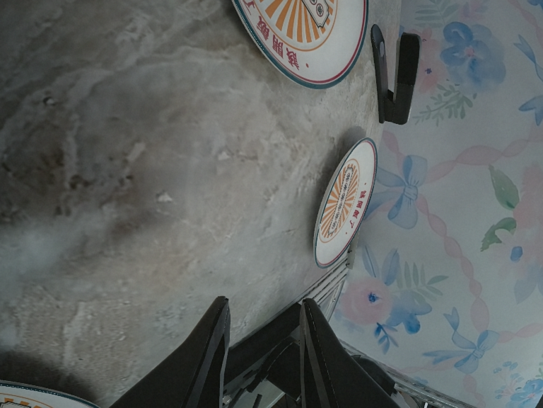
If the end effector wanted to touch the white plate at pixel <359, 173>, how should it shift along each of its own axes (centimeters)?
Right by 12.2 centimeters / down by 3.5 centimeters / forward by 24.3 centimeters
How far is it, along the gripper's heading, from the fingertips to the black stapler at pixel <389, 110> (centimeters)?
Roughly 28.5 centimeters
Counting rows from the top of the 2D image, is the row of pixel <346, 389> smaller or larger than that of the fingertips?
Larger
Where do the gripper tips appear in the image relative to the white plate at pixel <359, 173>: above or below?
Below
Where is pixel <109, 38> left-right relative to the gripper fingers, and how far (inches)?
Left by 2.5 inches
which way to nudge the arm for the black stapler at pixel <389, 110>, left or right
Right
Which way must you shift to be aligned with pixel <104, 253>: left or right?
Left
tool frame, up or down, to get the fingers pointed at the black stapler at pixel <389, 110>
Up
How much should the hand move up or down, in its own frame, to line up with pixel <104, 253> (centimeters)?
Up by 1.7 centimeters
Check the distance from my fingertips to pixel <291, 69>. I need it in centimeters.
Roughly 13.1 centimeters
